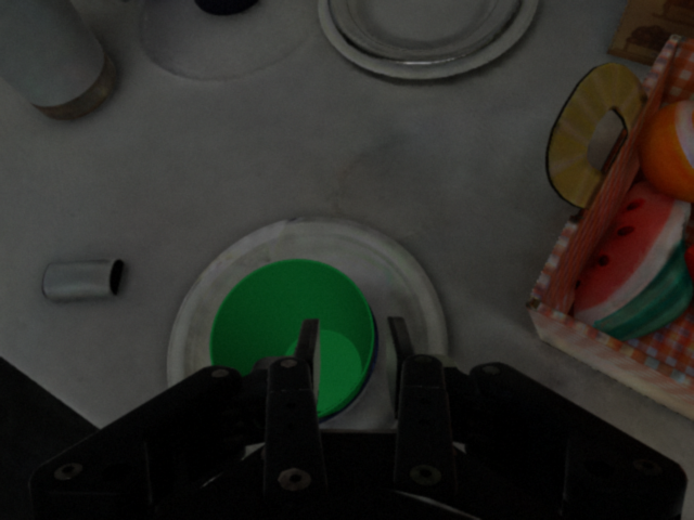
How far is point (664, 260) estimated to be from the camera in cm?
27.6

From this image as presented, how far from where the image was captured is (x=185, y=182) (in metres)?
0.42

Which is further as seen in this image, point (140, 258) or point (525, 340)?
point (140, 258)

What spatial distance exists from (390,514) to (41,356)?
0.38m

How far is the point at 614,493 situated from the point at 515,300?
24.5 centimetres

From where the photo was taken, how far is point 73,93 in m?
0.43

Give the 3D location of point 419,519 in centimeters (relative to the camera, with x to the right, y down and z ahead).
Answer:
(0.9, 3.2, 6.5)

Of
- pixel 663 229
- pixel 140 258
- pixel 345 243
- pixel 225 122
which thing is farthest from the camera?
pixel 225 122

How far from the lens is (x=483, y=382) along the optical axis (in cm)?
14.6

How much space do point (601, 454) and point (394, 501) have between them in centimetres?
6.8

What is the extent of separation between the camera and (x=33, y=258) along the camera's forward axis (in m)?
0.41

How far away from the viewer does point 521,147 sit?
0.39m

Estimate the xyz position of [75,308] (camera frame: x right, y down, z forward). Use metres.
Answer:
(-0.196, 0.035, 0.387)

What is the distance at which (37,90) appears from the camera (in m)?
0.42

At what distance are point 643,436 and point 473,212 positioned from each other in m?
0.17

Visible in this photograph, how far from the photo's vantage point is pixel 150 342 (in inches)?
14.48

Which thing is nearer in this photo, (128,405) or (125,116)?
(128,405)

